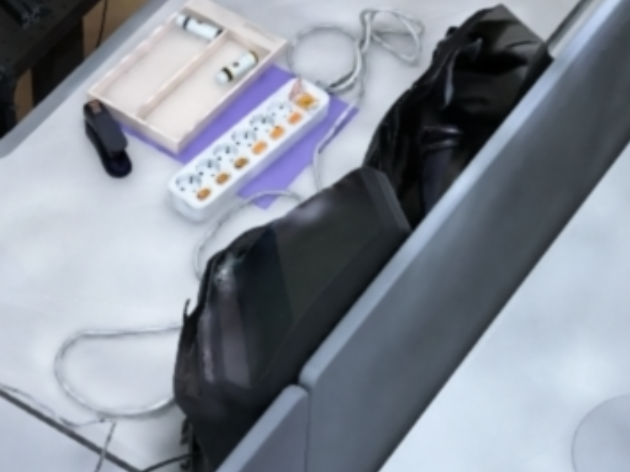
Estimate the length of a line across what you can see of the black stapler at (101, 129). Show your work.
Physical size ≈ 13.7 cm
Edge pixels: (87, 101), (126, 176)
Apparent size = √((126 - 87)² + (176 - 101)²) = 85 px
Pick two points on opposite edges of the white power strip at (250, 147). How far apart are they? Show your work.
Physical size ≈ 8.2 cm
Edge pixels: (233, 126), (266, 166)
Apparent size = √((266 - 233)² + (166 - 126)²) = 52 px
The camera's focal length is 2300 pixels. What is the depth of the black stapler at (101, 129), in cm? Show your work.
Distance from the camera = focal length · physical size / apparent size = 2300 · 13.7 / 85 = 370.7 cm
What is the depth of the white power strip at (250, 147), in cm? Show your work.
Distance from the camera = focal length · physical size / apparent size = 2300 · 8.2 / 52 = 362.7 cm
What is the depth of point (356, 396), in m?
2.935
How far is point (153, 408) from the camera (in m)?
3.181
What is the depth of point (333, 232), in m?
2.823
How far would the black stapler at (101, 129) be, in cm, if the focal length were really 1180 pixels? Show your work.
Distance from the camera = focal length · physical size / apparent size = 1180 · 13.7 / 85 = 190.2 cm
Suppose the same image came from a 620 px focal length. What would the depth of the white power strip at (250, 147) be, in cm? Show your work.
Distance from the camera = focal length · physical size / apparent size = 620 · 8.2 / 52 = 97.8 cm
